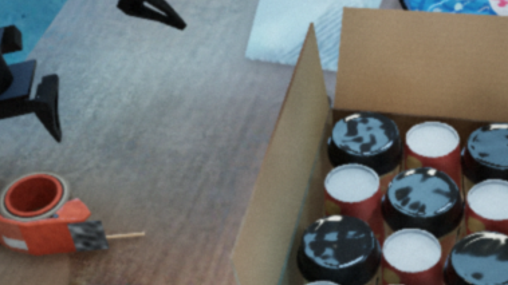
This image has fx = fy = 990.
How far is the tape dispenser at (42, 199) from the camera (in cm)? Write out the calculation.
Real size ≈ 11.1 cm
Endpoints: (40, 169), (48, 253)
Apparent size = √((48 - 40)² + (253 - 169)²) = 84 px
Depth = focal length · real size / apparent size = 990 · 11.1 / 84 = 130.8 cm
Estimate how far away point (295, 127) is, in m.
1.00
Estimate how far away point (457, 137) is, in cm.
106.3
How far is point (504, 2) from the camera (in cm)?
142.6
